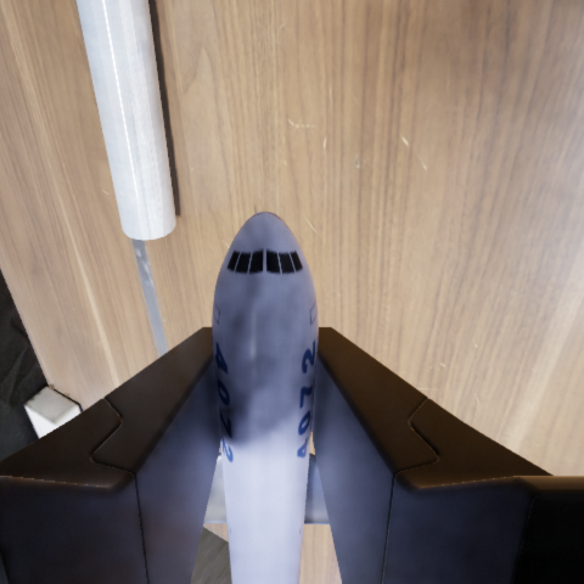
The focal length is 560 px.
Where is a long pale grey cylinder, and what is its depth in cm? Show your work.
Pixel: (153, 177)
Endpoints: (101, 121), (220, 110)
Size in pixels = √((220 − 101)² + (121 − 110)²) = 120 px
True size ≈ 8.4 cm
Depth = focal length × true size / size in pixels = 560 × 8.4 / 120 = 39.2 cm
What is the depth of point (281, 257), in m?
0.075
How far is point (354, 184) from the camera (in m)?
0.362
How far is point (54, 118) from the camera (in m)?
0.491
